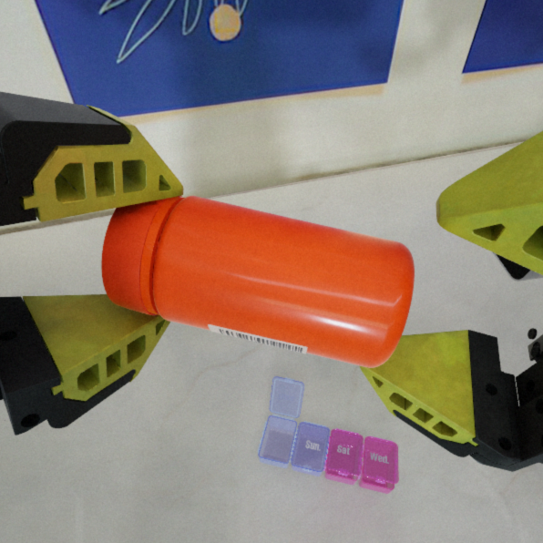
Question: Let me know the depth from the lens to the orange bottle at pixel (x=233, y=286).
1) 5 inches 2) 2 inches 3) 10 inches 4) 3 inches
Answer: 1) 5 inches

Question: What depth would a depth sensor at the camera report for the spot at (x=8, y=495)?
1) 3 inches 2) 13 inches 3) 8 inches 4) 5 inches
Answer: 2) 13 inches

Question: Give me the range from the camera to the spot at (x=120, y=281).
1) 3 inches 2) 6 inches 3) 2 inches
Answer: 2) 6 inches

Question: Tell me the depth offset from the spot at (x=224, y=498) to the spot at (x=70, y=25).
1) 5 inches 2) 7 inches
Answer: 1) 5 inches

